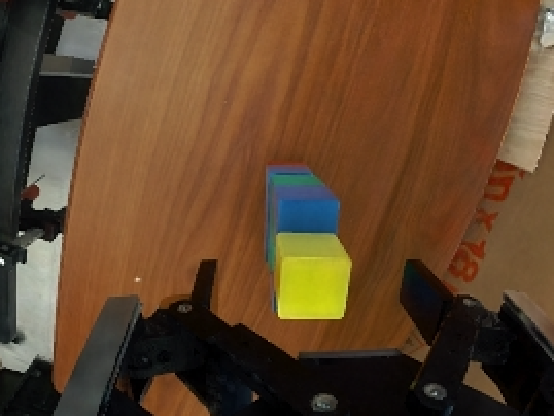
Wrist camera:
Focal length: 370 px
**Question:** Camera-wise, pixel (353, 299) or the yellow block seen at (297, 266), which is closer?
**Answer:** the yellow block seen at (297, 266)

**Question:** Camera-wise, pixel (101, 289) or pixel (143, 363), which is closer?
**Answer:** pixel (143, 363)

**Question:** Camera-wise, pixel (204, 293) or pixel (241, 361), which is closer?
**Answer:** pixel (241, 361)

